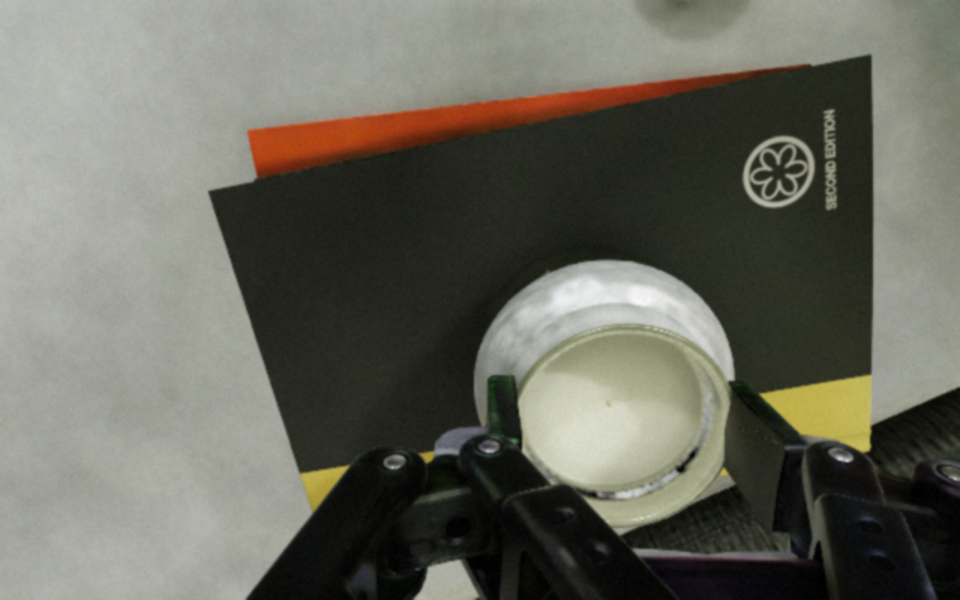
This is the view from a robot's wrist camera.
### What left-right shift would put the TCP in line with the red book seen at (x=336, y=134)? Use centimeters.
left 10.2cm

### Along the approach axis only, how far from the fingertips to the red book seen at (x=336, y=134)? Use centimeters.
approximately 11.0cm

